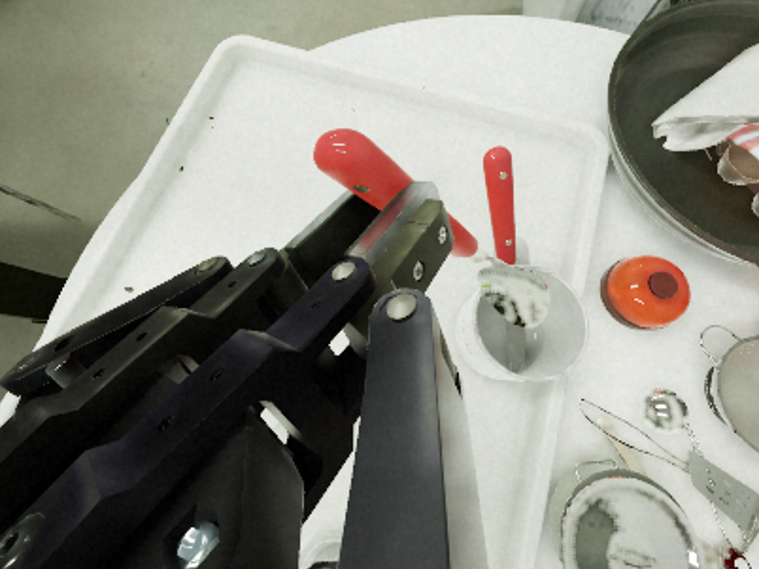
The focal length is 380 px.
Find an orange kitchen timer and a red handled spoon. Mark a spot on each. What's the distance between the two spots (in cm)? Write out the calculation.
Orange kitchen timer: pixel (659, 301), depth ≈ 32.8 cm
Red handled spoon: pixel (363, 161), depth ≈ 9.4 cm
Offset in the image plane ≈ 24.7 cm
Depth offset = 32.8 − 9.4 = 23.4 cm
Total distance = √(offset in the image plane² + depth offset²) = √(24.7² + 23.4²) = 34.0 cm
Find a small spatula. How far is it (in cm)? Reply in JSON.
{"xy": [750, 507], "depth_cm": 30.8}
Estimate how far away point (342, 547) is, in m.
0.041
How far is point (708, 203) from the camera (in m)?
0.392
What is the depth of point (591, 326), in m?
0.361
